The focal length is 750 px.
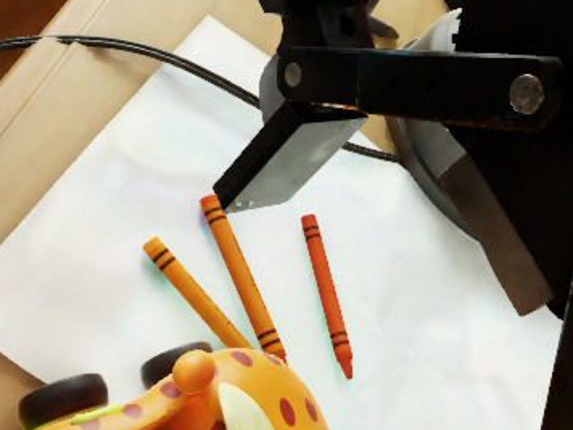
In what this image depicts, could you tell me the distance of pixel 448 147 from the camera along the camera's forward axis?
0.418 metres

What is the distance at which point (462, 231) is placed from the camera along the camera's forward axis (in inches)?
17.15

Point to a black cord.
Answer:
[152, 53]

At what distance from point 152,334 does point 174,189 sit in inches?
2.79

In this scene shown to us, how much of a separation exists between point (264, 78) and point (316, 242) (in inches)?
7.85

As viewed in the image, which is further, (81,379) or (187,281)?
(187,281)

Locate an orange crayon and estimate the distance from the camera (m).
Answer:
(214, 322), 0.315 m

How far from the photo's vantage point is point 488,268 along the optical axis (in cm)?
42.7

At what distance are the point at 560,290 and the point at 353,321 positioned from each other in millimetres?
246

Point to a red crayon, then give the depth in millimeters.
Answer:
[330, 313], 347 millimeters

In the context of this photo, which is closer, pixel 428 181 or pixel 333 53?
pixel 333 53

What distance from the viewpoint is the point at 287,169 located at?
177 millimetres

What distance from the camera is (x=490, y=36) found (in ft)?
0.397

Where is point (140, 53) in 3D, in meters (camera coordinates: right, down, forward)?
(-0.070, -0.079, 0.369)

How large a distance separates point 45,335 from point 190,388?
73 mm

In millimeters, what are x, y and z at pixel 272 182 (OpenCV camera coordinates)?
(-3, -8, 180)

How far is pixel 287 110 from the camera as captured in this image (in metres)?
0.160

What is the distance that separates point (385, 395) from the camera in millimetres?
345

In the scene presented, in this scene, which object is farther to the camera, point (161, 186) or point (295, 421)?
point (161, 186)

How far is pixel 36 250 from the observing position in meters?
0.296
